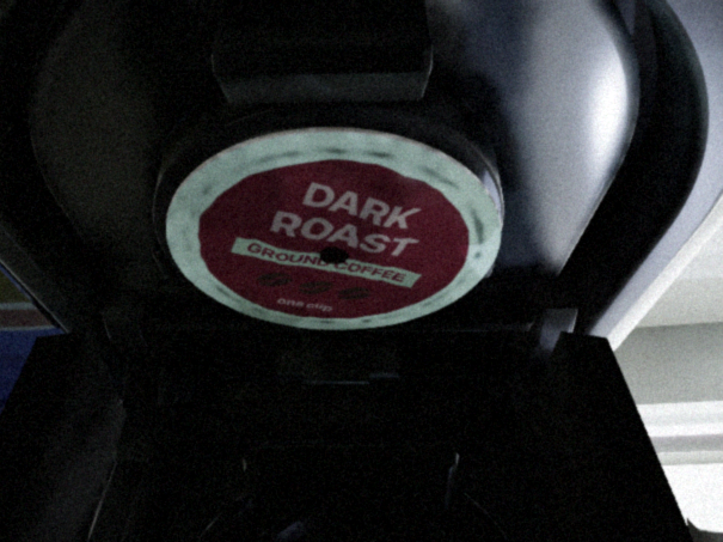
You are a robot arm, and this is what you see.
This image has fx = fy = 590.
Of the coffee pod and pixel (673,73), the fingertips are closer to the coffee pod.
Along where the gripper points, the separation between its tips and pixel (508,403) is 24 mm.
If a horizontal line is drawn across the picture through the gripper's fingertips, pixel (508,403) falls below it.
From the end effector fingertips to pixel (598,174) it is 51 mm.
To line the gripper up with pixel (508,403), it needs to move 44 mm to the right.
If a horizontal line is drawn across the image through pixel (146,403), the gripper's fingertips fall above it.
